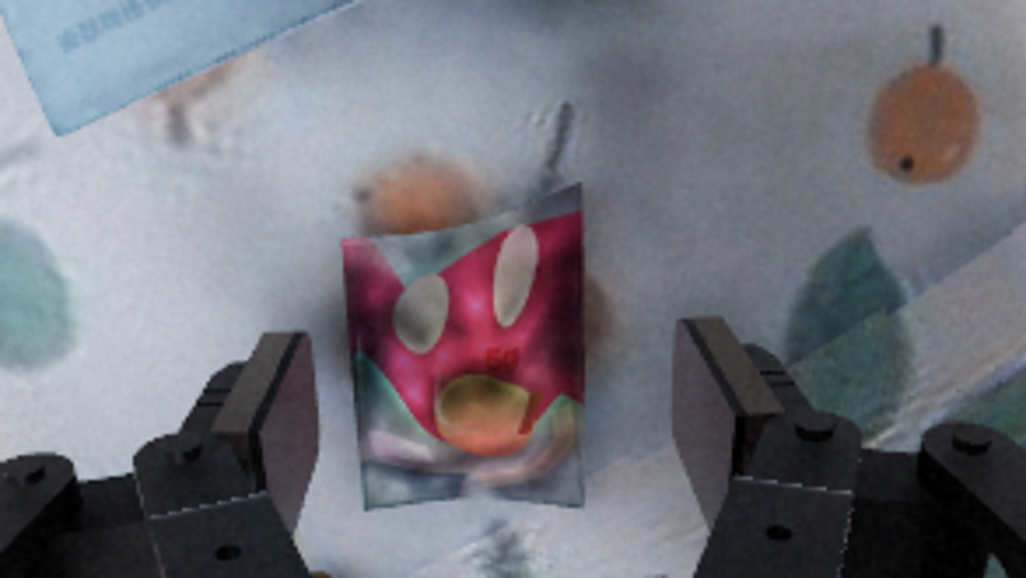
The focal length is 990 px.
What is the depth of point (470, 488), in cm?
18.5
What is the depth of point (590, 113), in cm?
16.8
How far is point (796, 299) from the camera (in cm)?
17.7
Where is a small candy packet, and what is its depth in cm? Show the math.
Position in the image: (453, 373)
Opposite edges: (350, 348), (584, 344)
Apparent size = √((584 − 350)² + (348 − 344)²) = 234 px
Actual size ≈ 4.2 cm
Depth = focal length × actual size ÷ apparent size = 990 × 4.2 ÷ 234 = 17.8 cm
